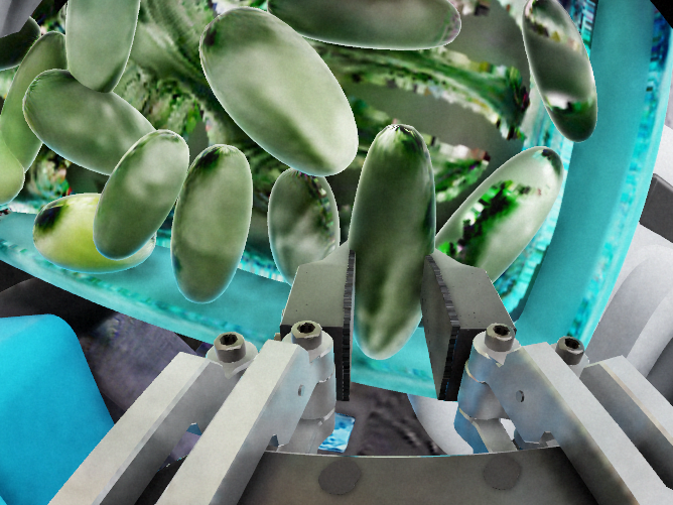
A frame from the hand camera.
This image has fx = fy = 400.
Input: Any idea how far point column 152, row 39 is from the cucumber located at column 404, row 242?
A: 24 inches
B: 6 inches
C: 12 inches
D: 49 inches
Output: B
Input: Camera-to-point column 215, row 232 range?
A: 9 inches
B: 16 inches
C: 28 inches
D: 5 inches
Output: D
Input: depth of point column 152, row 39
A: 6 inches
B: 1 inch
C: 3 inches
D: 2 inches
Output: A
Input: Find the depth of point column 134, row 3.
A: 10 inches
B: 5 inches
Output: B
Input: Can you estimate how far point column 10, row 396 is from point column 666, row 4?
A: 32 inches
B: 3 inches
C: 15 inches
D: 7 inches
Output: D
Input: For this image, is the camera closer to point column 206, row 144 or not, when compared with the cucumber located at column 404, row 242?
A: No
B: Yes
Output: A
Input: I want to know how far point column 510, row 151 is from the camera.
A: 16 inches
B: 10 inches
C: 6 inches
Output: C
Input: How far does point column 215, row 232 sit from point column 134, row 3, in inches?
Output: 4 inches
